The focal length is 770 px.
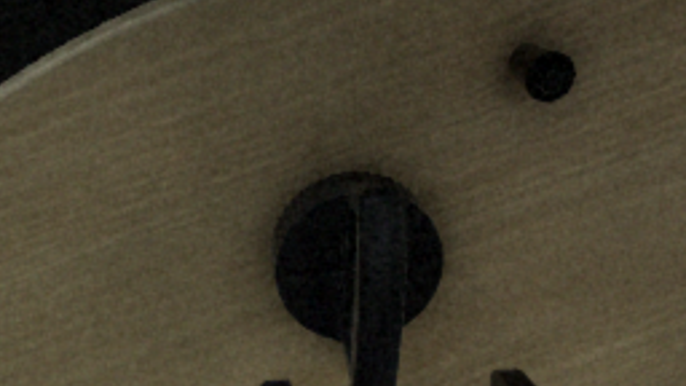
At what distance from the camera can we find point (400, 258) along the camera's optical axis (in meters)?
0.260

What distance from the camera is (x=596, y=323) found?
361 millimetres

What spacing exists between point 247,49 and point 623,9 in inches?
5.57

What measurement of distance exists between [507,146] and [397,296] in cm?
9.2

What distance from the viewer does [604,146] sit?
328 mm

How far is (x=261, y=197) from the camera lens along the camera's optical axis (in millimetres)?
312

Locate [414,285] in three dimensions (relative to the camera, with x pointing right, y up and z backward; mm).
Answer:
(28, -38, -314)

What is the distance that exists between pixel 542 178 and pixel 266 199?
114 millimetres

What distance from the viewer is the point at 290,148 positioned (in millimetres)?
307

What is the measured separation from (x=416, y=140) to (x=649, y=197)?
0.349 feet

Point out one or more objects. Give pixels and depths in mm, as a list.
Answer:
- black marker cap [545, 84]: 282 mm

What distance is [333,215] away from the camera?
297 millimetres

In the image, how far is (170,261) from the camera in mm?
317

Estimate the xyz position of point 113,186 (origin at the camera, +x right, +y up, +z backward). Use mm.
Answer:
(-91, 2, -301)

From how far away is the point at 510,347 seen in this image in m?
0.359
